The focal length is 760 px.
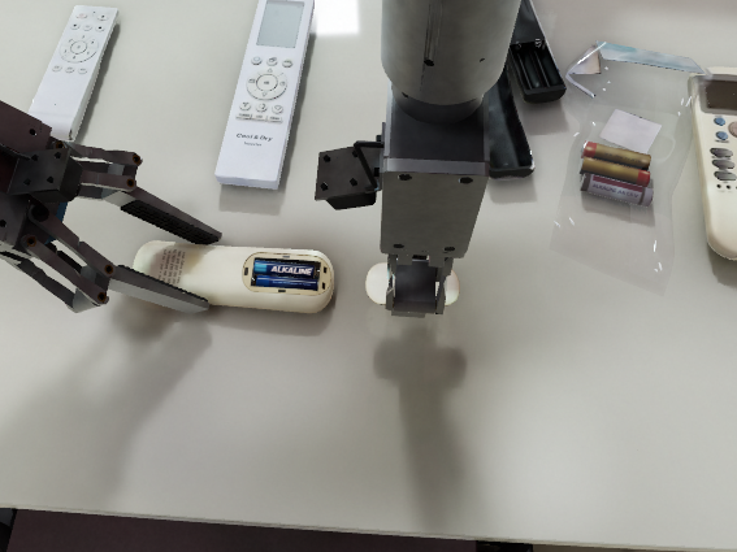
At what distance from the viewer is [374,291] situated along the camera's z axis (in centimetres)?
51.2

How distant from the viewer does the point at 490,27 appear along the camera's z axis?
0.24 metres

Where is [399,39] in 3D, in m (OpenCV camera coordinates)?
(0.010, -0.080, 0.251)

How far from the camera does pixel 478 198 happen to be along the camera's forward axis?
0.30 m

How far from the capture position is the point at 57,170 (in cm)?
41.4

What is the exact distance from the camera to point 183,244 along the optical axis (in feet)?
1.80

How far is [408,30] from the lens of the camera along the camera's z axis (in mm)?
243

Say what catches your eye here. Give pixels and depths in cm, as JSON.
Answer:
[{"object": "small white remote", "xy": [85, 33], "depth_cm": 62.5}, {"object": "cream remote control", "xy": [172, 265], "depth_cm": 54.1}, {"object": "clear plastic bag", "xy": [615, 170], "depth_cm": 56.8}, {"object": "cream ac remote", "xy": [735, 211], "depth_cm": 54.7}]

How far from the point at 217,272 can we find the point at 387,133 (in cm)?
27.5

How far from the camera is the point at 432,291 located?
0.42 meters

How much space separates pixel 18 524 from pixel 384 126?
2.679 ft

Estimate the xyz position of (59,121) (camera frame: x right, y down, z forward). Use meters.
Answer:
(-0.247, -0.123, 0.584)

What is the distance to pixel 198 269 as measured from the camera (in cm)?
54.0
